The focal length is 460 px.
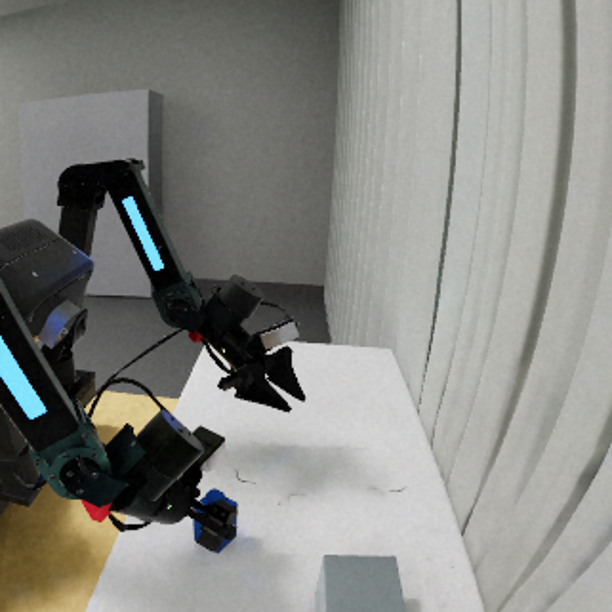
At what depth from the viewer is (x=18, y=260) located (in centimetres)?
36.3

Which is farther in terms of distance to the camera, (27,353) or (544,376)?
(544,376)

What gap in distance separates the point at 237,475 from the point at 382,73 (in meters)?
1.508

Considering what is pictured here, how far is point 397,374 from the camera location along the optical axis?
115.5 centimetres

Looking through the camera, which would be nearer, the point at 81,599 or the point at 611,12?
the point at 611,12

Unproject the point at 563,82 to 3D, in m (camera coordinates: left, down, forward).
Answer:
(-0.316, -0.271, 0.454)

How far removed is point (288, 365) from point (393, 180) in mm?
940

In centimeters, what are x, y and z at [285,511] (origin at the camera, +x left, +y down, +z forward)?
(2.7, 31.9, 66.3)

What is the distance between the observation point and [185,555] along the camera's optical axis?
55.3 centimetres

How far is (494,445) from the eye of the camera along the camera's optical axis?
605 mm

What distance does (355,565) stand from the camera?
1.574ft

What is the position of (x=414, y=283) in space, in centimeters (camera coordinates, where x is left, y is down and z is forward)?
(-27.0, -5.9, 112.1)

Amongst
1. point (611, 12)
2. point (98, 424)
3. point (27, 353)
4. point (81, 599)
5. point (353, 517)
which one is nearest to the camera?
point (27, 353)

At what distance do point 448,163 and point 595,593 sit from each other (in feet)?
2.661

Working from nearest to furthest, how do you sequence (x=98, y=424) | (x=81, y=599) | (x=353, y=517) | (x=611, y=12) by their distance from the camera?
(x=611, y=12), (x=81, y=599), (x=353, y=517), (x=98, y=424)

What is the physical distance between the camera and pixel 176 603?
474 mm

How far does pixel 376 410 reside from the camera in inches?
38.53

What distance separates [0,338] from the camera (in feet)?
0.939

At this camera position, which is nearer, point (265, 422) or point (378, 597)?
point (378, 597)

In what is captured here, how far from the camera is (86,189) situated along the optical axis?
23.70 inches

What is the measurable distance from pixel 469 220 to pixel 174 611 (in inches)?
29.95

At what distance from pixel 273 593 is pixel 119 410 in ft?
1.884

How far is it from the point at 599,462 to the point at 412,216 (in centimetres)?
86.6
